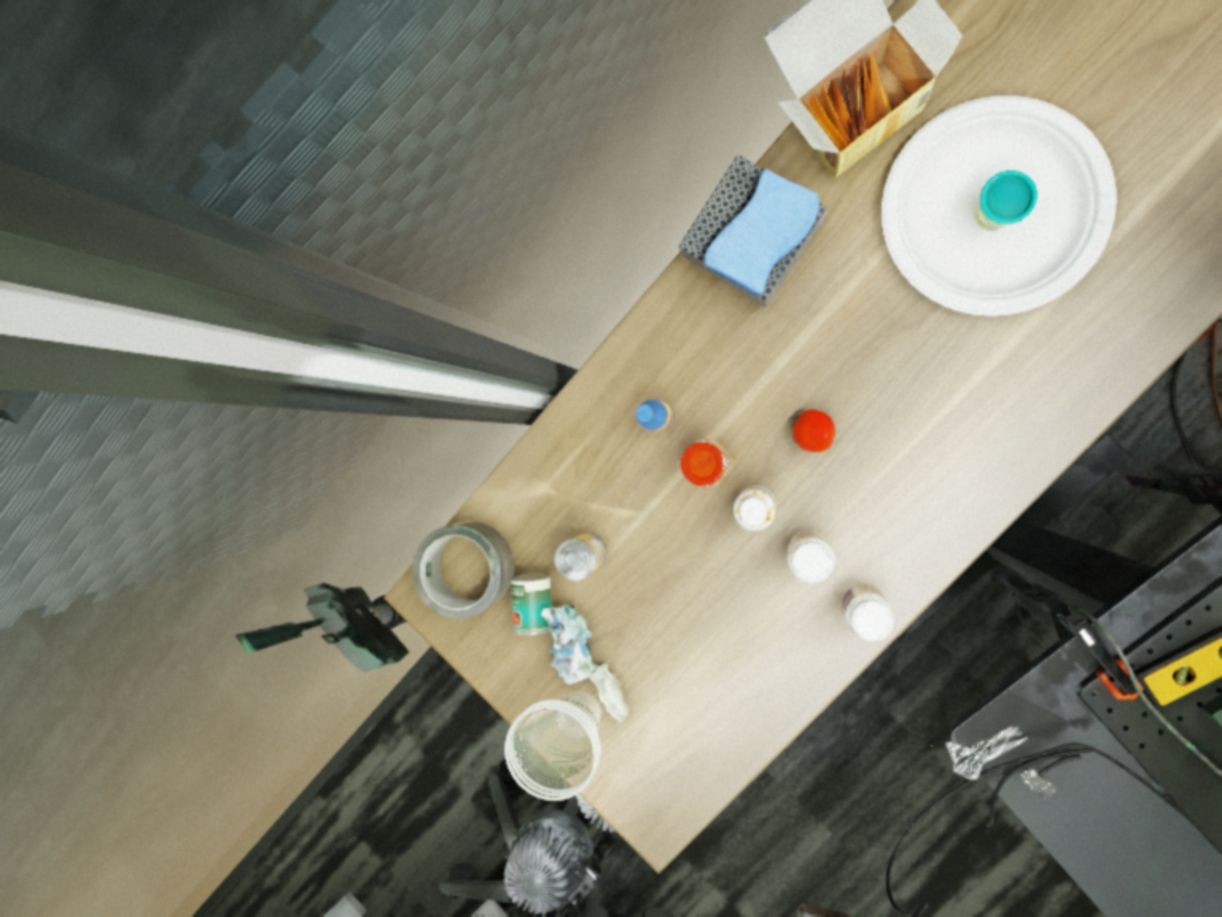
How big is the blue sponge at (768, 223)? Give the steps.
Physical size: about 11.1 cm
Edges: (729, 280), (797, 184)
Size in pixels = sqrt((797 - 729)^2 + (280 - 184)^2) = 118 px
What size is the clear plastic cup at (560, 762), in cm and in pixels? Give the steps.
Physical size: about 9.5 cm
Edges: (517, 718), (585, 787)
Size in pixels = sqrt((585 - 517)^2 + (787 - 718)^2) = 97 px
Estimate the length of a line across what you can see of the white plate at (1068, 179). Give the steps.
Physical size: about 21.8 cm
Edges: (921, 128), (1076, 283)
Size in pixels = sqrt((1076 - 921)^2 + (283 - 128)^2) = 219 px
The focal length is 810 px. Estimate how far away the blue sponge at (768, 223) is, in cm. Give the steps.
Distance from the camera = focal length * physical size / size in pixels = 810 * 11.1 / 118 = 76.2 cm
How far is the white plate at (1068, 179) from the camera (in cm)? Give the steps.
Distance from the camera = focal length * physical size / size in pixels = 810 * 21.8 / 219 = 80.6 cm
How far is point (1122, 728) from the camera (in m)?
0.915
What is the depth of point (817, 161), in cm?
86.6
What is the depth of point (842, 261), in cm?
86.3
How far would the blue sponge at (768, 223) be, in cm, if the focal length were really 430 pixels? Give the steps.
Distance from the camera = focal length * physical size / size in pixels = 430 * 11.1 / 118 = 40.4 cm
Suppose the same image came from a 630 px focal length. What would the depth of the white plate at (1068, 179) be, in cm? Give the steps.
Distance from the camera = focal length * physical size / size in pixels = 630 * 21.8 / 219 = 62.7 cm
